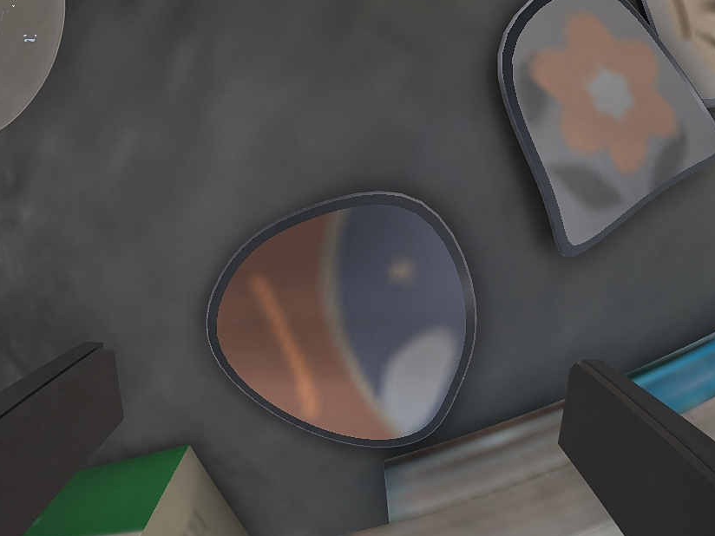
Operator: Is the orange blue rounded disc at (301, 322) small enough across to fit a 20 centimetres opening?
[A] Yes
[B] No
Robot: A
Operator: Please report the distance between the lens and the orange blue rounded disc at (301, 322).
[A] 25 centimetres
[B] 55 centimetres
[C] 5 centimetres
[D] 11 centimetres
Robot: D
